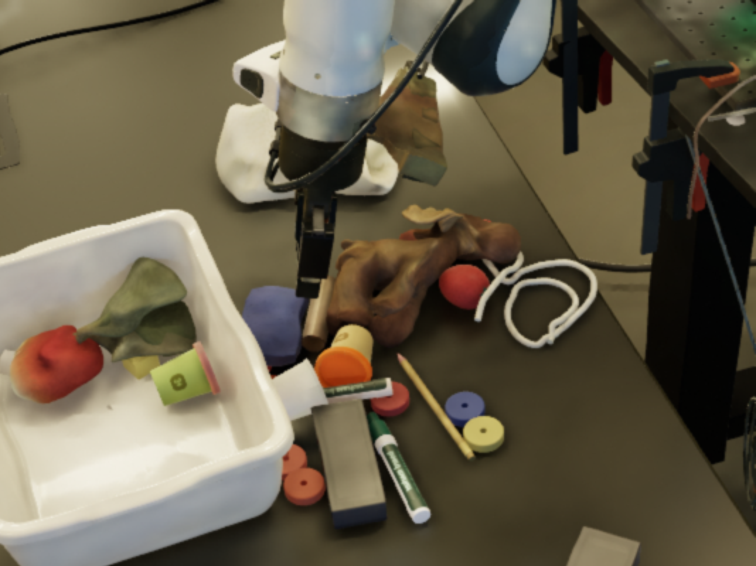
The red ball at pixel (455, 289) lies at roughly 1.4 m from the camera.
